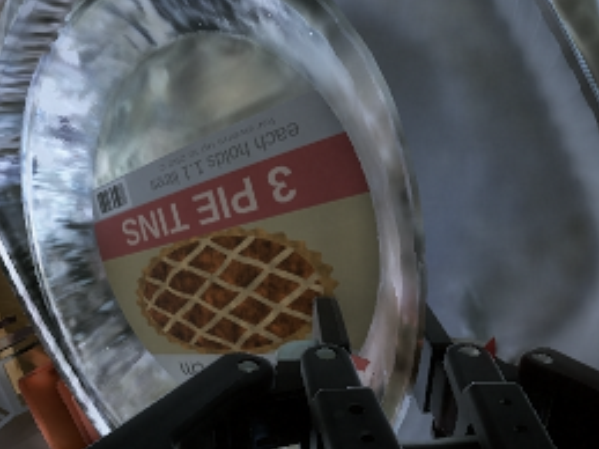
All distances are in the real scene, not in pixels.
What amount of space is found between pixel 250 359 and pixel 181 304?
0.132 meters

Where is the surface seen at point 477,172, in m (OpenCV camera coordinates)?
(0.061, -0.018, 0.176)

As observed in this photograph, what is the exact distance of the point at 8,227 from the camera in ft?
0.954

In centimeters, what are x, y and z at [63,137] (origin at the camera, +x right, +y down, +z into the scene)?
(-12.0, -4.5, 25.4)

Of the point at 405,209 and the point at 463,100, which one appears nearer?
the point at 405,209

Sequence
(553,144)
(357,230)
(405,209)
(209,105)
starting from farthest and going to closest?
(209,105) → (357,230) → (553,144) → (405,209)

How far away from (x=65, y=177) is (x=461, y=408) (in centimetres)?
23.3

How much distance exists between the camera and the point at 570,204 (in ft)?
0.526

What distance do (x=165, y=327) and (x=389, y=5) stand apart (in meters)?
0.179

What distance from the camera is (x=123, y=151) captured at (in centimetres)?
24.7

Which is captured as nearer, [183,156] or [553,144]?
[553,144]

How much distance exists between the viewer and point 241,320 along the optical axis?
22.1cm

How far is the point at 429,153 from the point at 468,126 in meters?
0.019

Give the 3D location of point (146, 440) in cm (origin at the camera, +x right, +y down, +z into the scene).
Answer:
(-2.6, 3.8, 8.6)

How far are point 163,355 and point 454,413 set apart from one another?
0.176 meters

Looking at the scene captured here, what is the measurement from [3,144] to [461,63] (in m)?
0.256

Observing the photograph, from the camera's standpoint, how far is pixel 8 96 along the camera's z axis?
241 millimetres

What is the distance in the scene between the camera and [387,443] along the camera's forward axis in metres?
0.083

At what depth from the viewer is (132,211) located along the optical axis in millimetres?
250

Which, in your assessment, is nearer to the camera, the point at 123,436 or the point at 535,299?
the point at 123,436

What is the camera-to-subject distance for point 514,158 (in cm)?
16.7

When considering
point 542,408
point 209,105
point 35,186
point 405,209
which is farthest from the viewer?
point 35,186

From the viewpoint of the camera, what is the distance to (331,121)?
0.576ft
